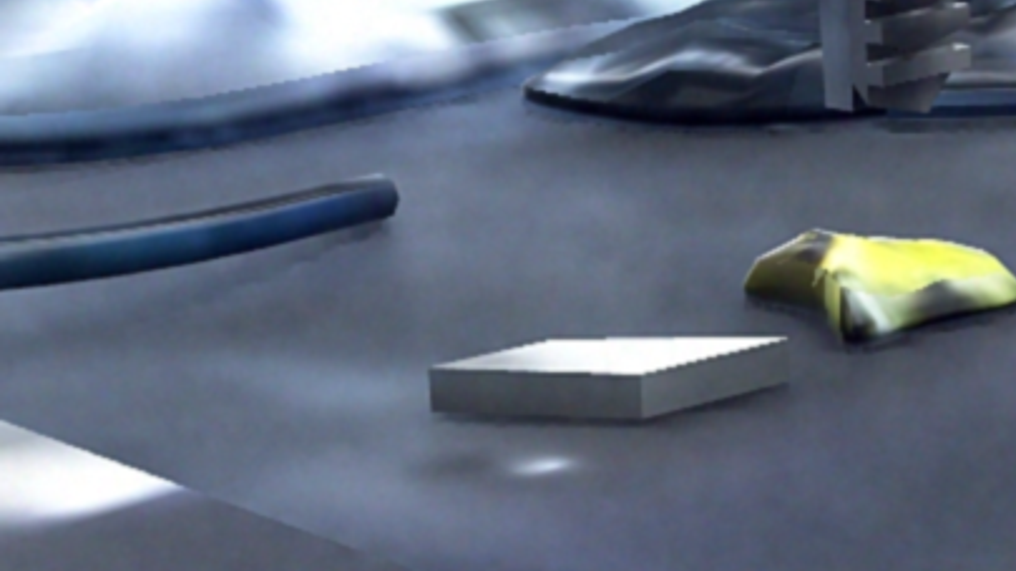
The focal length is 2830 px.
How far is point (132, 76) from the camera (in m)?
0.521
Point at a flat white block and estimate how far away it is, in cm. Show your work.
Position in the image: (506, 388)
Endpoints: (430, 381), (789, 375)
Apparent span = sqrt((789 - 430)**2 + (381 - 375)**2) = 359 px
Physical span ~ 4.6 cm
Distance = focal length * physical span / apparent span = 2830 * 4.6 / 359 = 36.3 cm
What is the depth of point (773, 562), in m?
0.305
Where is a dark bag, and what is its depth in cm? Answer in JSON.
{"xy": [700, 54], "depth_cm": 52.4}
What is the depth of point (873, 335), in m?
0.381
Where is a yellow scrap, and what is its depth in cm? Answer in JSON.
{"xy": [808, 267], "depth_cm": 39.7}
